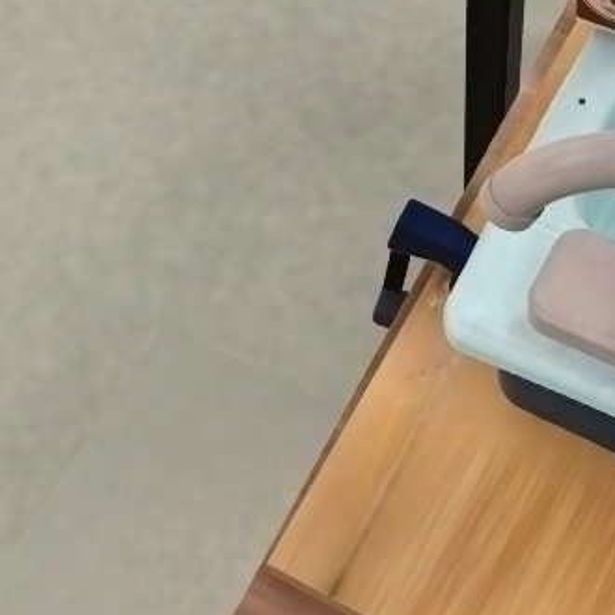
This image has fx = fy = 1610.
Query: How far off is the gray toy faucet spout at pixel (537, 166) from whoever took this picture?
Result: About 52.9 cm
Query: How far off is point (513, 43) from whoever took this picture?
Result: About 127.6 cm
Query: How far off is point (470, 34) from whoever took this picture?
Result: About 126.8 cm
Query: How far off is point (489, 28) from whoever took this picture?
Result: About 125.0 cm
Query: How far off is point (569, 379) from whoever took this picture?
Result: About 66.4 cm
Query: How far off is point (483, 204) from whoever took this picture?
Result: About 54.8 cm
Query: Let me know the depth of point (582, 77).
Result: About 73.3 cm
